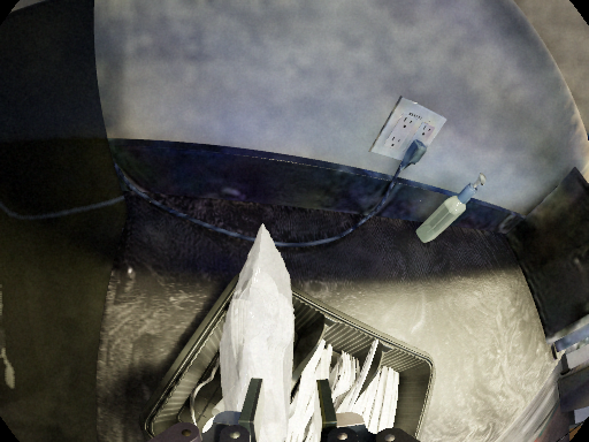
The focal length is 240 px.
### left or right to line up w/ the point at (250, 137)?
left

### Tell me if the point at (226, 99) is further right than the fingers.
no

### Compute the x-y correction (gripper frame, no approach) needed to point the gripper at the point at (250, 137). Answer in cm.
left by 6.5 centimetres and up by 22.3 centimetres

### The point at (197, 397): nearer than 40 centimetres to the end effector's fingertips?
yes

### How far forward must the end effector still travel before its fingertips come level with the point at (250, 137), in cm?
24.0 centimetres

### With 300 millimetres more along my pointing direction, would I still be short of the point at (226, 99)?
no

